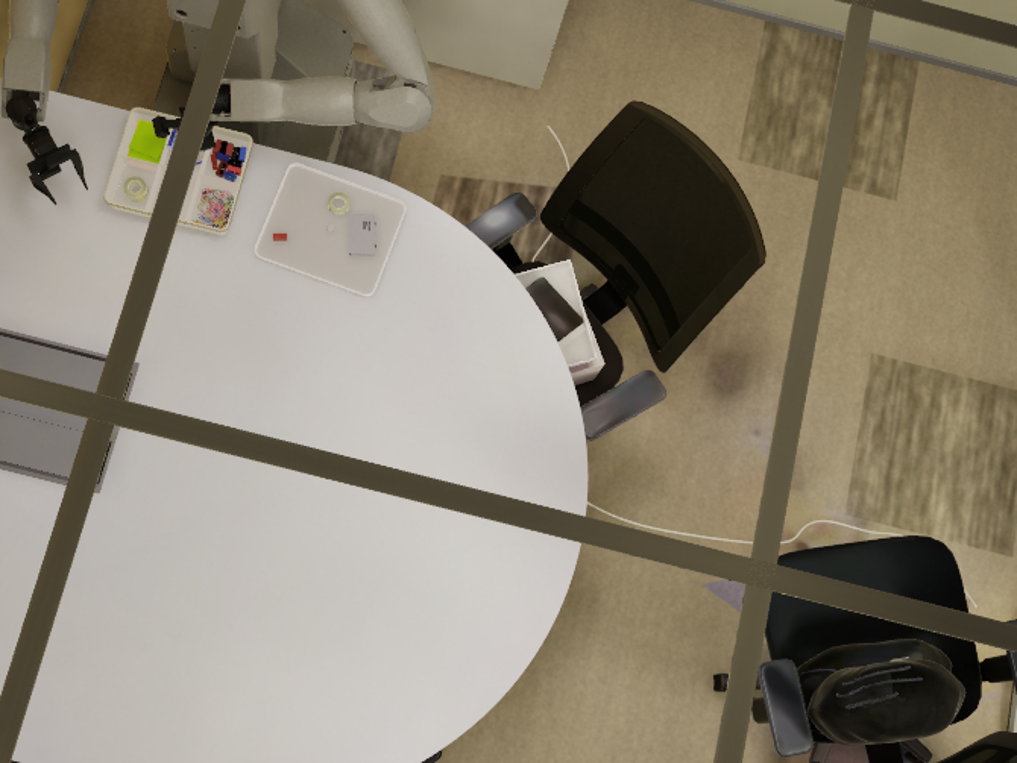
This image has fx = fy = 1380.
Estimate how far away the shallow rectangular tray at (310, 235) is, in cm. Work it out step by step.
Actual size ≈ 30.1 cm
Opposite edges: (271, 207), (391, 251)
Size in the image = √((391 − 271)² + (251 − 207)²) = 128 px
Depth = focal length × actual size / size in the image = 1380 × 30.1 / 128 = 324.5 cm
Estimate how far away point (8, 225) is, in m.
3.186
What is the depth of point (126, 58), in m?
4.082
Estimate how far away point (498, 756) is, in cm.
369.0
